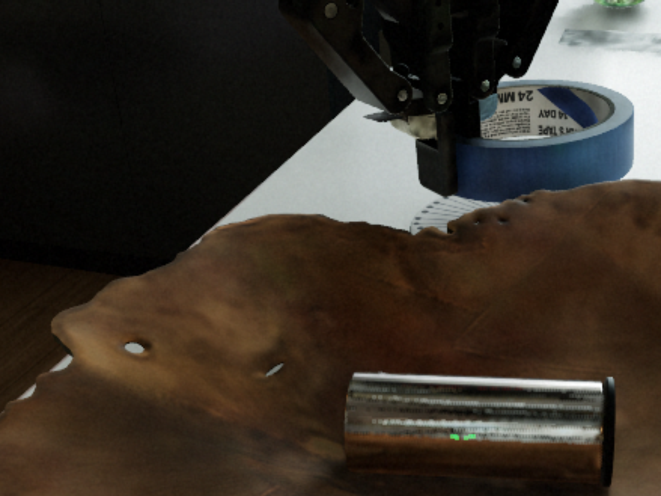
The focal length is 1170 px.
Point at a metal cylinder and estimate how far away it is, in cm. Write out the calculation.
Position in the image: (444, 433)
Edges: (345, 425), (614, 432)
Apparent span = √((614 - 345)² + (432 - 425)²) = 269 px
Physical span ≈ 8.0 cm
Depth = focal length · physical span / apparent span = 1170 · 8.0 / 269 = 34.8 cm
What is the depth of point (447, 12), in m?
0.452
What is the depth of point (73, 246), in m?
2.067
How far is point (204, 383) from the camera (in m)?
0.384
